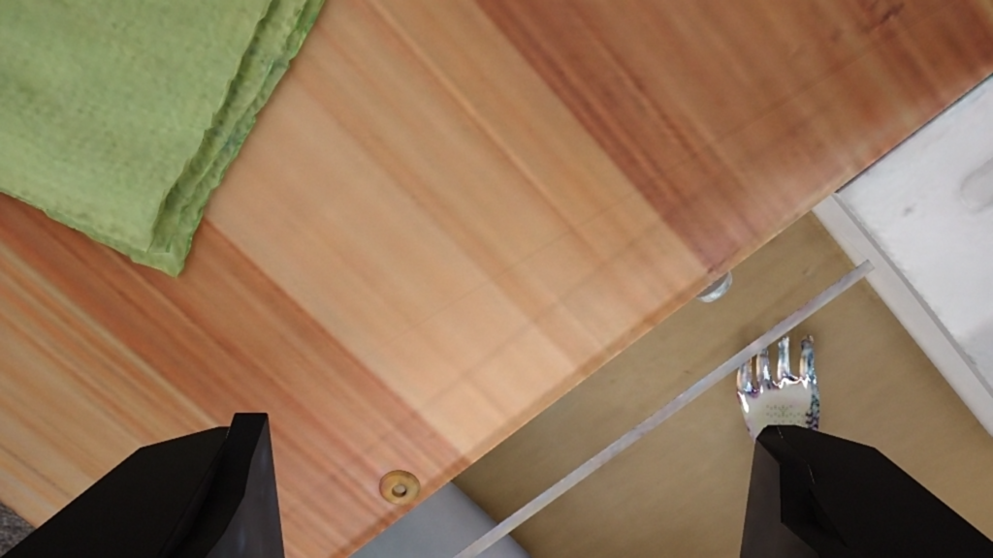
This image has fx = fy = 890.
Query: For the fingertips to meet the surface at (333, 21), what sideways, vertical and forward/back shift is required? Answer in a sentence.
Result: To touch the surface at (333, 21), the robot must shift its gripper 2.8 cm to the left, 4.3 cm up and 6.6 cm forward.
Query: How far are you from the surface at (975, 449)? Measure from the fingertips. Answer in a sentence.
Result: From the fingertips, the distance to the surface at (975, 449) comes to 25.5 cm.
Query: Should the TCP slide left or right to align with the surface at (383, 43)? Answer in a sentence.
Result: To reach the surface at (383, 43), the hand has to go left.
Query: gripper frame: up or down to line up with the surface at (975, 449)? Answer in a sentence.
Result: In the tool frame, the vertical direction toward the surface at (975, 449) is down.
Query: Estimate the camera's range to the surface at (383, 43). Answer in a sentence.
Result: From where the picture was taken, the surface at (383, 43) is about 14.4 cm away.
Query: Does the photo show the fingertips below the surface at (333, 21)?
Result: Yes.
